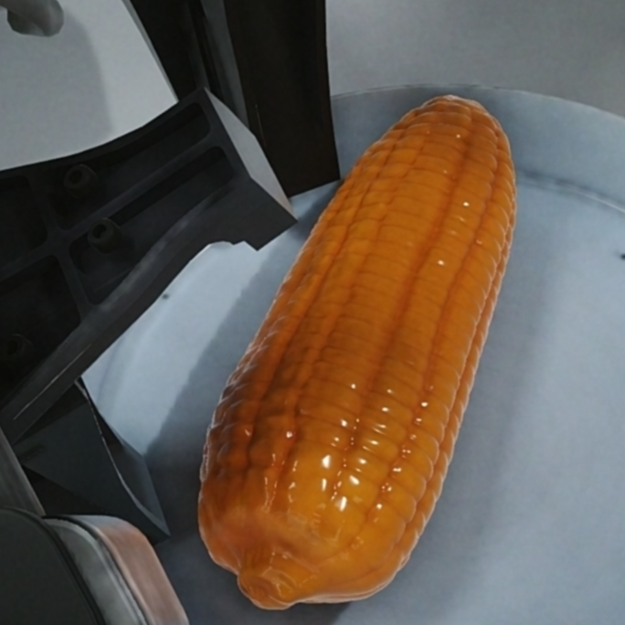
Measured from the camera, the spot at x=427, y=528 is 13.7 inches away.
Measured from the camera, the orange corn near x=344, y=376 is 12.5 inches away.
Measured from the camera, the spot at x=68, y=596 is 7.5 inches away.
